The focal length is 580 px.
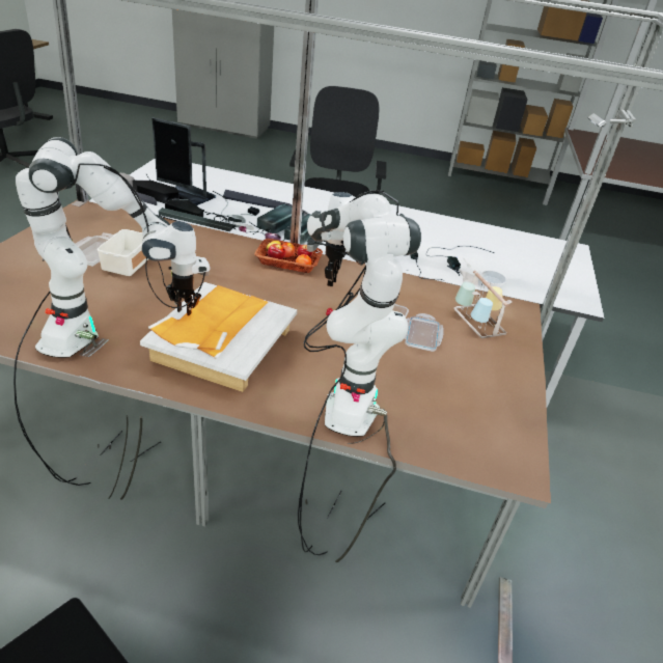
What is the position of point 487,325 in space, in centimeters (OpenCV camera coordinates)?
(67.9, -2.7, 254.8)

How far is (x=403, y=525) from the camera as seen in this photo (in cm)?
252.7

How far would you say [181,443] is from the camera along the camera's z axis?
276.4 cm

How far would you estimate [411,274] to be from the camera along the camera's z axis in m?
2.84

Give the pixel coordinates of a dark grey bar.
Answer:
[254,200]

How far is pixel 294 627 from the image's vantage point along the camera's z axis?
6.976ft

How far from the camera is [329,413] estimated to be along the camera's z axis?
1.97 metres

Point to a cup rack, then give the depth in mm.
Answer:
(488,285), 2463 mm

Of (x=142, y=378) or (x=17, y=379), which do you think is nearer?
(x=142, y=378)

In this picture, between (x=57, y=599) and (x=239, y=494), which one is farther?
(x=239, y=494)

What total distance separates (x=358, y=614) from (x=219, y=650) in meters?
0.52

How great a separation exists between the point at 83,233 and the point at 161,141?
67.0cm

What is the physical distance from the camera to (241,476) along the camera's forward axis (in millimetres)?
2645

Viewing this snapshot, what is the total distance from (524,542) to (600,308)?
1136 millimetres

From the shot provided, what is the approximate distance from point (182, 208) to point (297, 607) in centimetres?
201.2

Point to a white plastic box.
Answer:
(125, 242)

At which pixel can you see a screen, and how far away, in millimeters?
(171,138), 3060 millimeters

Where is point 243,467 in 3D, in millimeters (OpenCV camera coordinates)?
(-406, 626, 2689)

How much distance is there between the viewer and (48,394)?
9.604ft

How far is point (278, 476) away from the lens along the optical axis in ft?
8.75

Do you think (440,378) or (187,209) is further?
(187,209)

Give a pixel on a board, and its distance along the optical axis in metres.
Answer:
[244,354], 2.060 metres
